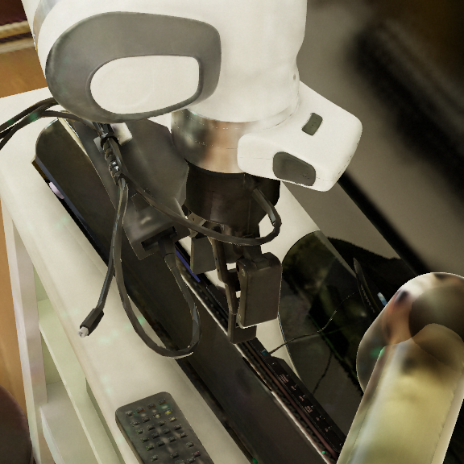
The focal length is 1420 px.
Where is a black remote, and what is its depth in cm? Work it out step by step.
Pixel: (147, 419)
Opposite edges: (134, 455), (188, 421)
Apparent size = sqrt((188 - 134)^2 + (455 - 421)^2) = 64 px
Real size ≈ 5.7 cm
Depth = focal length * real size / apparent size = 1420 * 5.7 / 64 = 126.5 cm
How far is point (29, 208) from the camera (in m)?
1.492
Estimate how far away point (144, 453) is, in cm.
121.8
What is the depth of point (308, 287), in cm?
138.2
